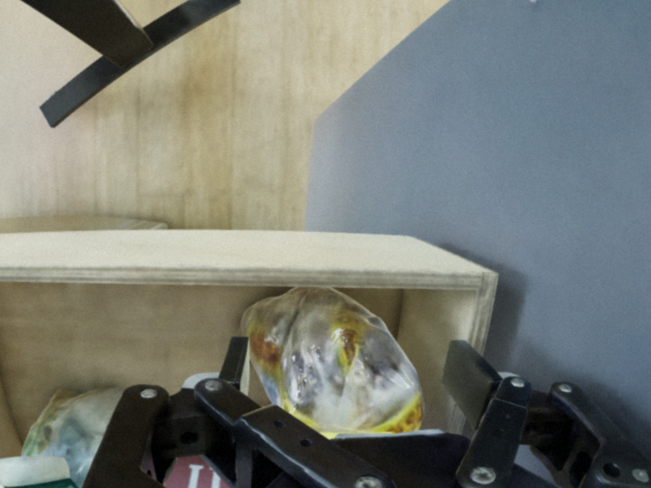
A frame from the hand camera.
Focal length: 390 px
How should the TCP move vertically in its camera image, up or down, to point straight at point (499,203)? up
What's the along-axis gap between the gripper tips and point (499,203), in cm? 3.6 cm
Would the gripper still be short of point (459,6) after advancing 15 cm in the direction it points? no
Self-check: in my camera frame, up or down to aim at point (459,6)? up
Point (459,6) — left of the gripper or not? no
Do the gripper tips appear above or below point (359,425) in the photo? above
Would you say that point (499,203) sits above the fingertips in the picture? yes
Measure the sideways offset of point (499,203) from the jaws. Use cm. right: 8.9 cm
